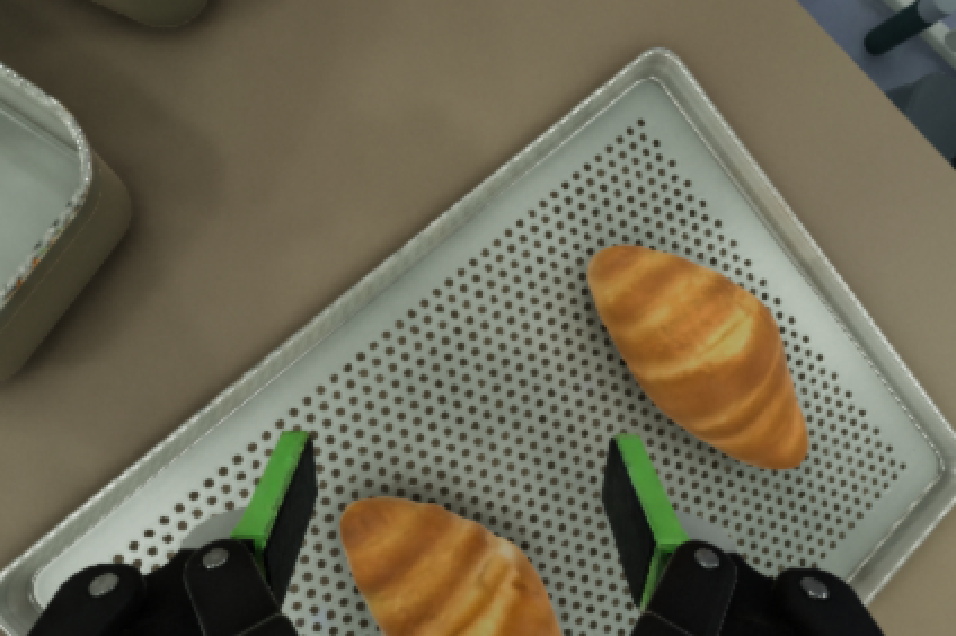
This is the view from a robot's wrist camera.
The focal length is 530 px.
how should the end effector move to reach the silver perforated tray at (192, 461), relative to itself
left by 12.2 centimetres / down by 6.1 centimetres / forward by 6.4 centimetres
Move the end effector until it points at the surface at (553, 30) — how far in each direction, sideways and vertical?
right by 5.2 centimetres / up by 11.6 centimetres
Distance the end effector must still advance to draw even with the surface at (553, 30)?
approx. 19.9 centimetres
Sideways move to line up with the brown bread seen at (700, 328), please.
right by 11.0 centimetres
What's the range from the camera to the brown bread seen at (700, 328)?
approx. 24.1 centimetres
how far ahead along the gripper direction is the surface at (880, 384)
approx. 13.2 centimetres
Which way is the surface at (880, 384) from the fingertips, left or right, and how far?
right by 24.6 centimetres
